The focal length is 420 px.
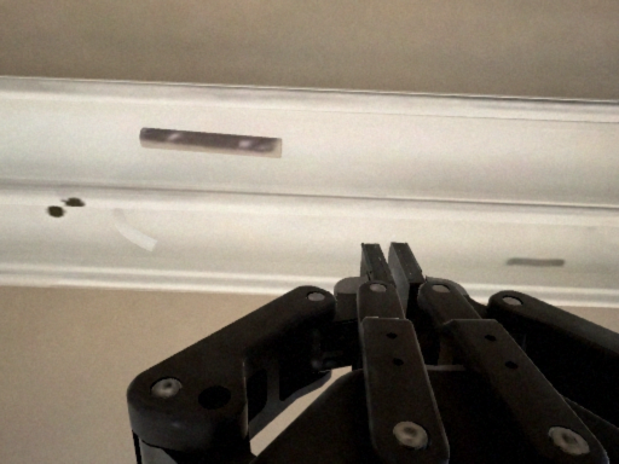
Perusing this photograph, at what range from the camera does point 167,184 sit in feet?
0.644

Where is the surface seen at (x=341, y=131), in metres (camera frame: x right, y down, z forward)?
(0.015, -0.047, 0.194)

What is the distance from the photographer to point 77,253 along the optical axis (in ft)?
0.710

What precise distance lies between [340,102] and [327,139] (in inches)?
1.15

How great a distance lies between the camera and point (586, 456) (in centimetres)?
6.3

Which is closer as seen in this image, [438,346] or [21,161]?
[438,346]

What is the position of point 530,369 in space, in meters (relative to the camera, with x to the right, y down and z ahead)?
(0.044, 0.027, 0.082)

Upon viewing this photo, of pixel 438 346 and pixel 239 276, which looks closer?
pixel 438 346

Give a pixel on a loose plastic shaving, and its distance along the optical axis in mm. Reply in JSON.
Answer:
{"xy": [121, 218], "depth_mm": 203}

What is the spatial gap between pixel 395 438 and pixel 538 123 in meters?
0.178

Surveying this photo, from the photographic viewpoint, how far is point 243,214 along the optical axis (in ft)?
0.684

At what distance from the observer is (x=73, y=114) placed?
192 mm

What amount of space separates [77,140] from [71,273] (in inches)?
2.48

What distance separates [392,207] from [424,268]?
5.0 centimetres

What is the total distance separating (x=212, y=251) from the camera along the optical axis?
216mm

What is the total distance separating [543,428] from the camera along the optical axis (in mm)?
68

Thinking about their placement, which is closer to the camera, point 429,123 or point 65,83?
point 65,83

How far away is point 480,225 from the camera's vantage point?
0.210m
